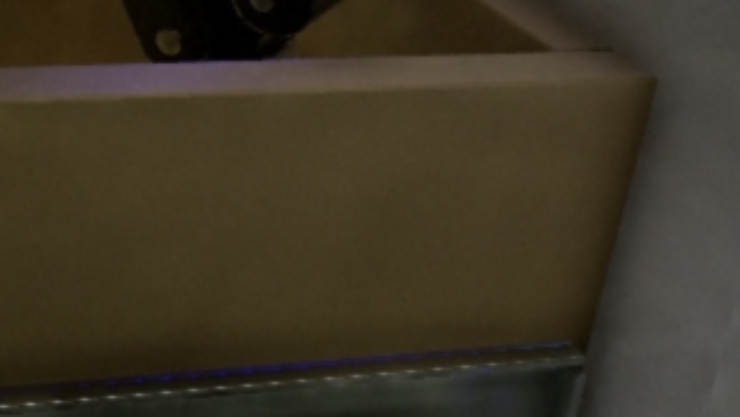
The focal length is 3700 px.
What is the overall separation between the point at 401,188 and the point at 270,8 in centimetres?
3.7

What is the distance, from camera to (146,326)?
0.557 meters

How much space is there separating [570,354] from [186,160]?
0.086 metres

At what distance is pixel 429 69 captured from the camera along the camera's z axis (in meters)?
0.574

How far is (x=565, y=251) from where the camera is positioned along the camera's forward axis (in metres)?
0.599

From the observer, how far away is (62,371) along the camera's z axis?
0.552 metres

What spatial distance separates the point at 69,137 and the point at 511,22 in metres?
0.099

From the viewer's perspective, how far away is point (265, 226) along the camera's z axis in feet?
1.842

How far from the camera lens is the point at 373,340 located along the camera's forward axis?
58.4 centimetres

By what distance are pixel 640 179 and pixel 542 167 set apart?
19 mm

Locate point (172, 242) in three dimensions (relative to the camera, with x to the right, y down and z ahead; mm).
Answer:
(-30, 5, 553)

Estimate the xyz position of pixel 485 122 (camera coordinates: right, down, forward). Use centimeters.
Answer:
(1.8, -1.3, 57.7)

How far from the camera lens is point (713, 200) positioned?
584 millimetres

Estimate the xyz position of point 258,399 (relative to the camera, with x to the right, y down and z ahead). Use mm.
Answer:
(-17, 30, 575)

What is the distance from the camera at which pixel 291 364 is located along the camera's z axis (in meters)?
0.576

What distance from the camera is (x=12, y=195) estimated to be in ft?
1.749

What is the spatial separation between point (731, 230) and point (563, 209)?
0.097 ft
